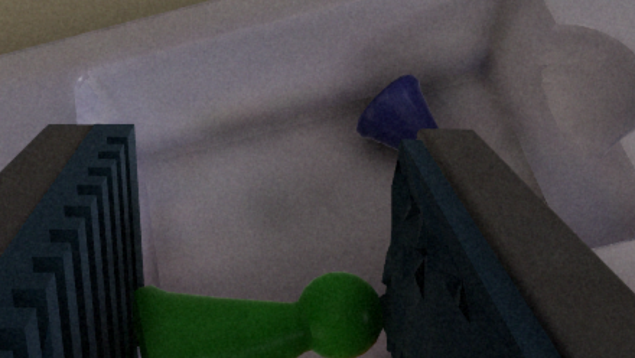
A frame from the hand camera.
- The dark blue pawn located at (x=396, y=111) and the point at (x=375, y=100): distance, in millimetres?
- The actual distance between the dark blue pawn located at (x=396, y=111) and the point at (x=375, y=100) is close to 5 millimetres.
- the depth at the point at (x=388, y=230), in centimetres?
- The z-distance from the camera to the point at (x=388, y=230) is 15.0 centimetres.
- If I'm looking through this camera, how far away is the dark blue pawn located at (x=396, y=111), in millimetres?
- The dark blue pawn located at (x=396, y=111) sits 147 millimetres from the camera.
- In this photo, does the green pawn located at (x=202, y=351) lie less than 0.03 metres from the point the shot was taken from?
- No
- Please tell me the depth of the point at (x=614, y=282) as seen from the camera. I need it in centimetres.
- The point at (x=614, y=282) appears at a camera distance of 4.5 centimetres.
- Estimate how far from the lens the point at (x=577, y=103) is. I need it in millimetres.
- The distance from the camera to the point at (x=577, y=103) is 142 millimetres.
